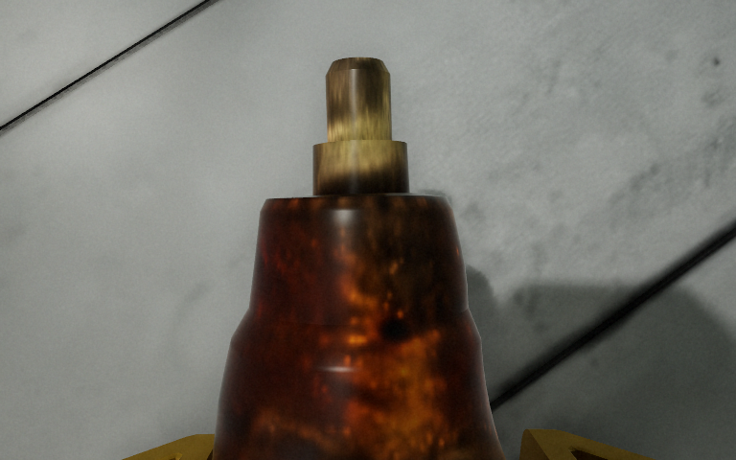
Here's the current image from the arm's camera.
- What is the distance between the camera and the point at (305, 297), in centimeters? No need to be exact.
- 6 cm
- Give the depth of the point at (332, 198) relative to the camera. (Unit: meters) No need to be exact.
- 0.06 m
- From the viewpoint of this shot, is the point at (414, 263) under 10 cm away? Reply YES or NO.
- YES
